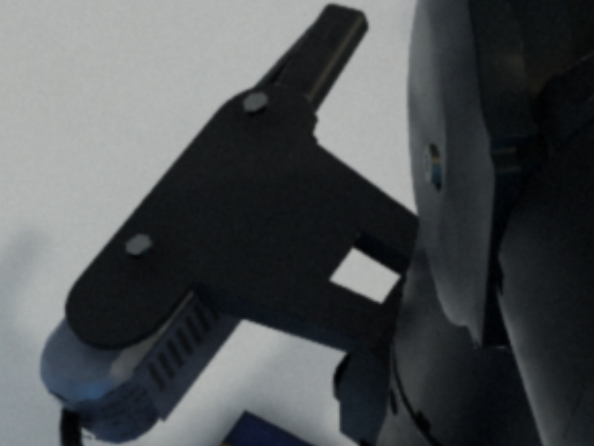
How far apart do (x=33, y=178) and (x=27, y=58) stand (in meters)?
0.06

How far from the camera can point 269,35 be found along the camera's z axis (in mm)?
663

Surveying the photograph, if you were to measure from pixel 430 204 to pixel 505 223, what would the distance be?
0.03m

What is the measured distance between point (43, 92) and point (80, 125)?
0.02 m

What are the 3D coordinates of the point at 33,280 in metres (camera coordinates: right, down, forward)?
(-0.093, 0.020, 0.599)

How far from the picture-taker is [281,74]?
0.41m

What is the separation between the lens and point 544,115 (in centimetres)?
23.3

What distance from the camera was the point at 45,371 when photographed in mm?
367

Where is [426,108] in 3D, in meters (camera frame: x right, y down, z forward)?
(0.020, -0.017, 0.263)

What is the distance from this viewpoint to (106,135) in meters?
0.63

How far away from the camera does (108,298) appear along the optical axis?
0.37m

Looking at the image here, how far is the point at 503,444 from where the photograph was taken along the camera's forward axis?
319 mm

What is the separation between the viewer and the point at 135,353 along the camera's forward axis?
363 mm

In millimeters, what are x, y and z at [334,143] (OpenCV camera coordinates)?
(14, -30, 637)

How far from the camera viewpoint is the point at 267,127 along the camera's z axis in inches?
15.34
